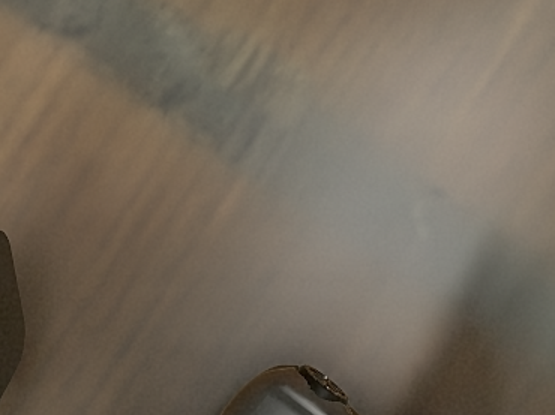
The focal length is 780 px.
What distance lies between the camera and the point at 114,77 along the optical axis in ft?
0.545

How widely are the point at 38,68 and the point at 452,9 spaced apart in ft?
0.289

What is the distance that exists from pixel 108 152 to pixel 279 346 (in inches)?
2.14

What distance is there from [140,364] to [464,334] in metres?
0.068

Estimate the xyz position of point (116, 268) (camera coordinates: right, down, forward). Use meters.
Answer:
(-0.034, 0.013, 0.166)

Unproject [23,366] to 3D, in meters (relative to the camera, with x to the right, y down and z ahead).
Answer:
(-0.053, 0.033, 0.166)

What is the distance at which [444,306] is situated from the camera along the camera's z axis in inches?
6.40

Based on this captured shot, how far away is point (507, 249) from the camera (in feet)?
0.532

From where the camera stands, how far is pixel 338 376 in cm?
16.3

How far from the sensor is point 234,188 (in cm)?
16.5

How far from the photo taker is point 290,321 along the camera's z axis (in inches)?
6.45

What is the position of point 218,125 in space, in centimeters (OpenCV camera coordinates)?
(-1.2, -1.7, 16.5)

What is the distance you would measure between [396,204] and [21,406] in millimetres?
89

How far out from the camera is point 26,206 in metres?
0.166

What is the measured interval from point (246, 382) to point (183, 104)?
0.196ft

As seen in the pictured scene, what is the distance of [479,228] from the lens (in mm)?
162

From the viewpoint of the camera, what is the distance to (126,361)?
16.5cm

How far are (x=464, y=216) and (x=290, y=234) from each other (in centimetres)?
3.7
